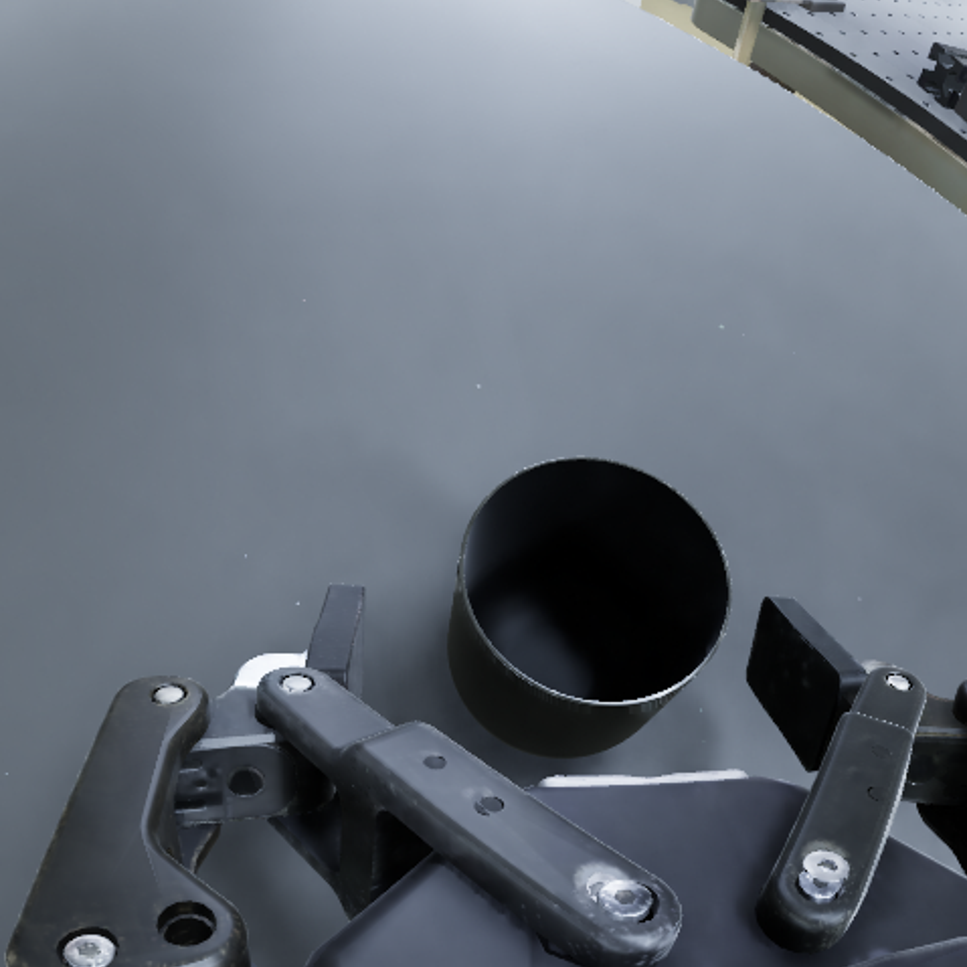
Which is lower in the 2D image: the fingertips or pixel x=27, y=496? the fingertips
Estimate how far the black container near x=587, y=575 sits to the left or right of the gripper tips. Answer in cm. 1.0 right
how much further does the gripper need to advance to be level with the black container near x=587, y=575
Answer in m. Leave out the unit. 0.016
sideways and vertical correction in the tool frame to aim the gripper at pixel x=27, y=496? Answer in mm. 145 left; 11 up
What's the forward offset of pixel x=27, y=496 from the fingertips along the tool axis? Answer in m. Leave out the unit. 0.038
